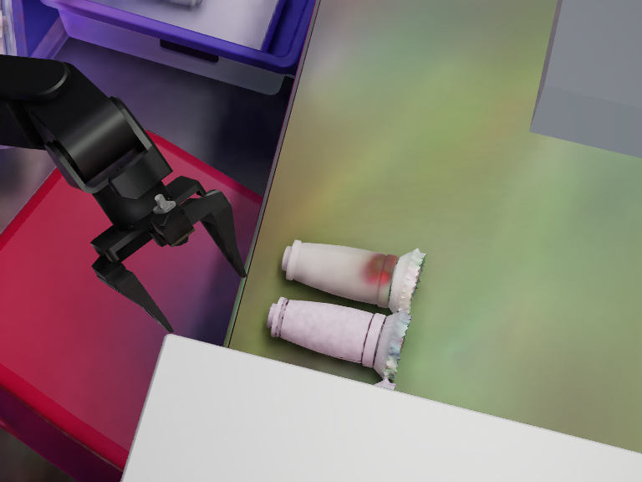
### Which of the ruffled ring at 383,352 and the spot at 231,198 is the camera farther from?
The spot at 231,198.

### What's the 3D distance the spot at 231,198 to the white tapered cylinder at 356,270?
Approximately 1.2 ft.

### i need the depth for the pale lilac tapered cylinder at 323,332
Approximately 6.0 ft.

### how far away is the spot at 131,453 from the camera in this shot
Approximately 4.4 ft.

